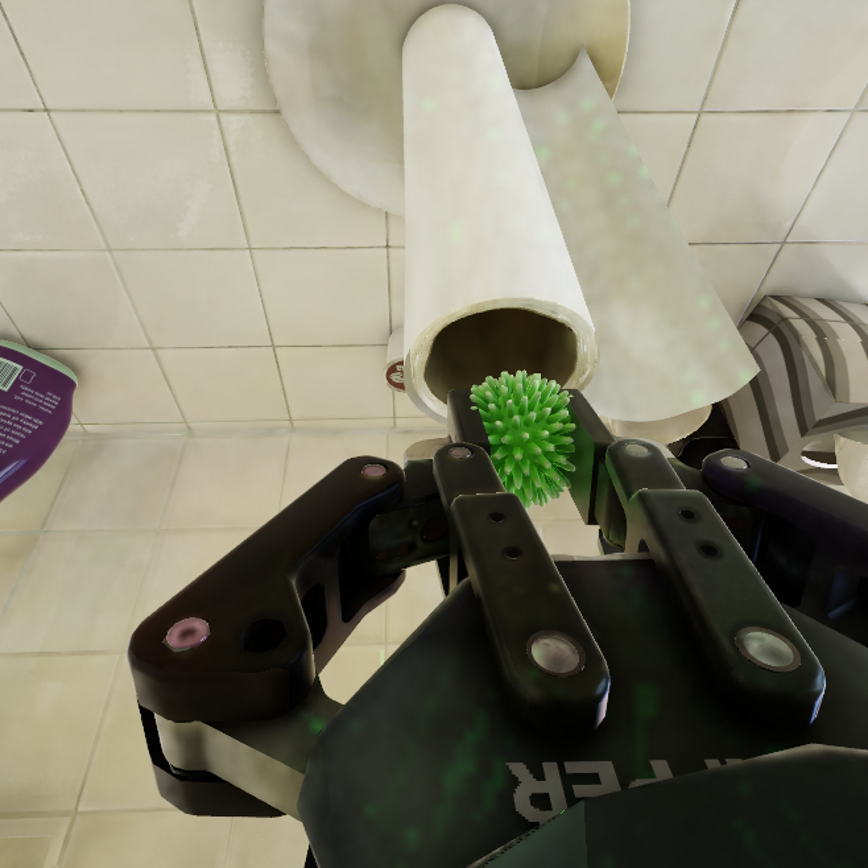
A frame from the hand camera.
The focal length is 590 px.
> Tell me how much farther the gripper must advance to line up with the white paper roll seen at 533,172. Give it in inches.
3.3 inches.
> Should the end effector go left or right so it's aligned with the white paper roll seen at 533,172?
Right.
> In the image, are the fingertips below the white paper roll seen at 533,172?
Yes.
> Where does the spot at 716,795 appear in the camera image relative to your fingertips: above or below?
Below.
